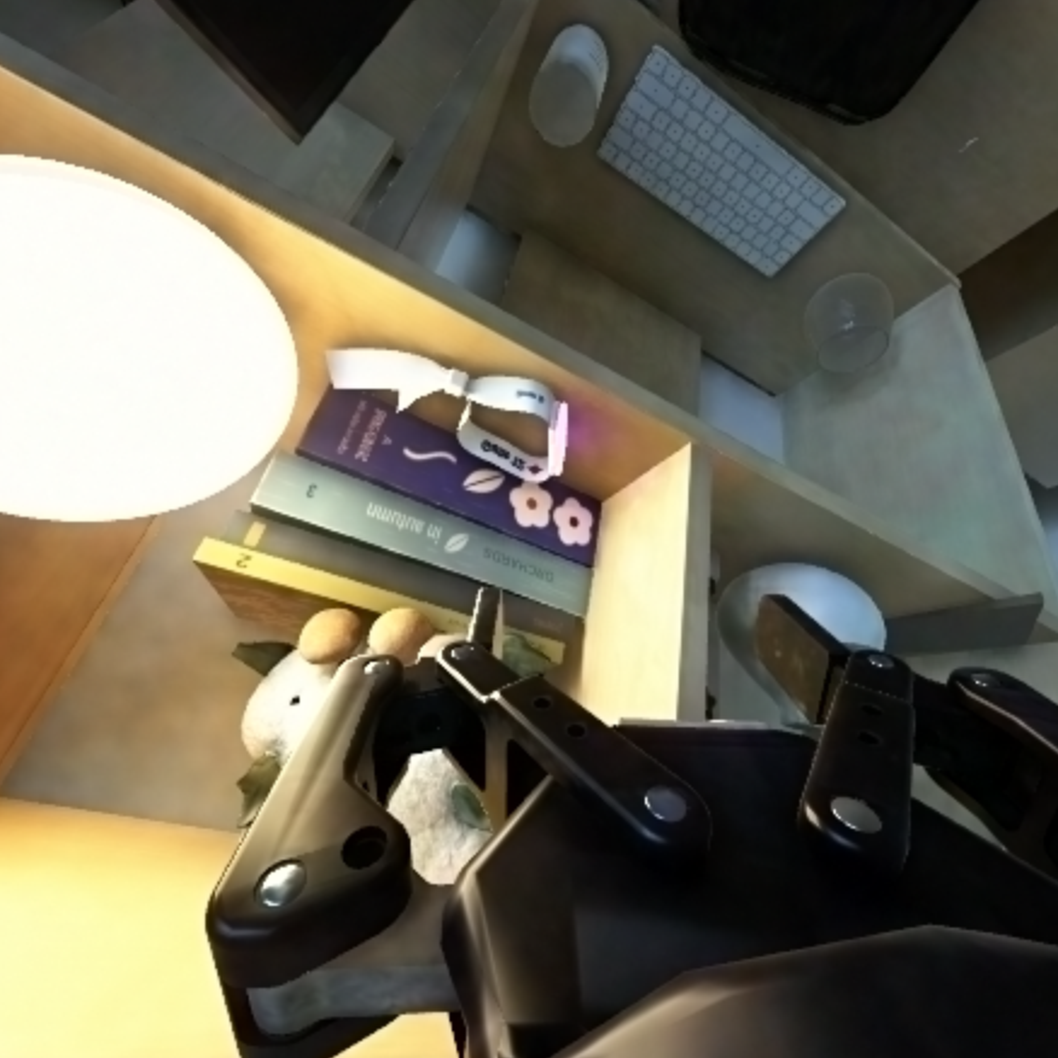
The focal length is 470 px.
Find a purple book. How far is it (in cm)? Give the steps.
Pixel: (373, 438)
Opposite edges: (312, 416), (598, 527)
Size in the image = sqrt((598 - 312)**2 + (527 - 416)**2) = 307 px
Real size ~ 19.2 cm
Distance = focal length * real size / size in the image = 470 * 19.2 / 307 = 29.4 cm
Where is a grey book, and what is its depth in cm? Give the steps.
Pixel: (293, 489)
Opposite edges: (261, 479), (591, 590)
Size in the image = sqrt((591 - 261)**2 + (590 - 479)**2) = 348 px
Real size ~ 20.4 cm
Distance = focal length * real size / size in the image = 470 * 20.4 / 348 = 27.6 cm
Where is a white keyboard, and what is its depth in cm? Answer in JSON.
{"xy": [687, 124], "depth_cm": 50.8}
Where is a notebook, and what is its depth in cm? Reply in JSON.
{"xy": [948, 629], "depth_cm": 40.2}
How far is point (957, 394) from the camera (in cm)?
54.1
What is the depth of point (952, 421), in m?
0.54
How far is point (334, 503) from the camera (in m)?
0.26
